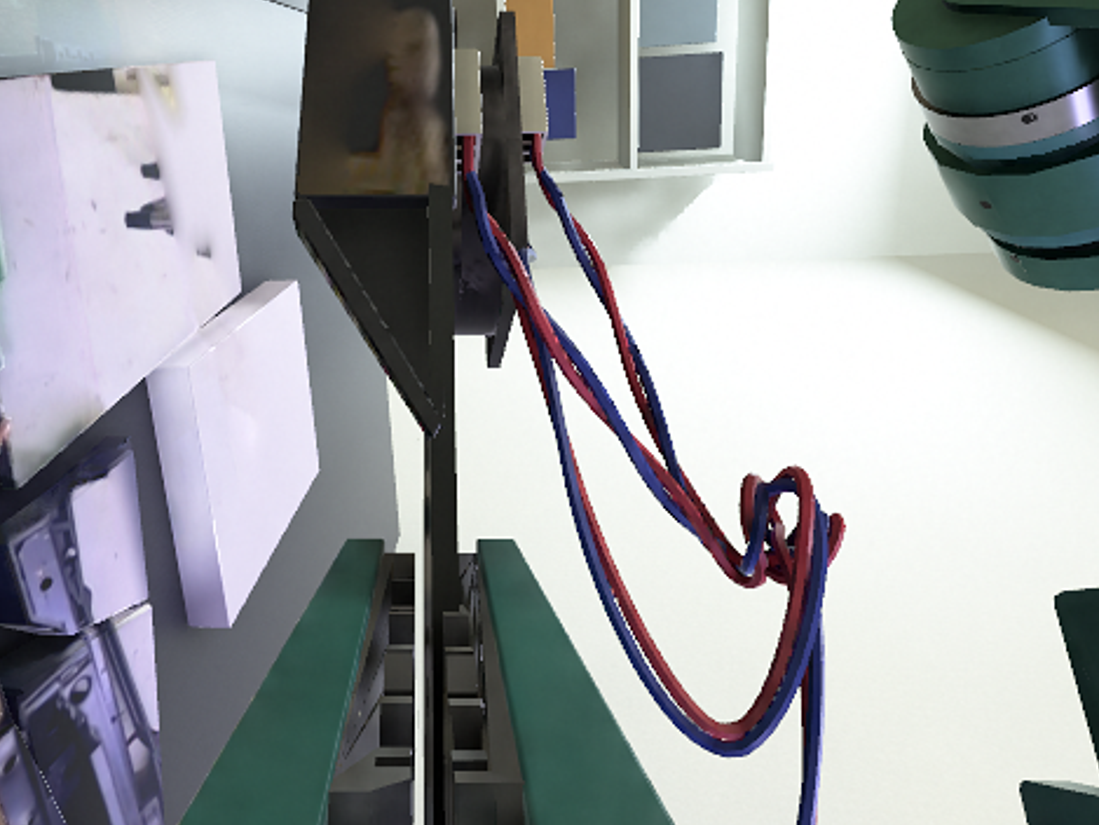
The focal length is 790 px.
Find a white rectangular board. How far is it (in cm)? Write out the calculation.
Location: (134, 202)
Edge pixels: (72, 73), (119, 400)
Span in the image = sqrt((119 - 72)**2 + (400 - 73)**2) = 330 px
True span ~ 17.4 cm
Depth = focal length * true span / span in the image = 790 * 17.4 / 330 = 41.7 cm
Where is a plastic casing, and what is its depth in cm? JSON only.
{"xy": [29, 563], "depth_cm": 31.9}
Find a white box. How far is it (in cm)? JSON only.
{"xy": [242, 446], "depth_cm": 55.6}
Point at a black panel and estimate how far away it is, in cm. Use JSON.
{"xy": [366, 237], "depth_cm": 7.5}
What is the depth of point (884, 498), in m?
1.32
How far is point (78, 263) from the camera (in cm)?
40.0
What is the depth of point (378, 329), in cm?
7.1
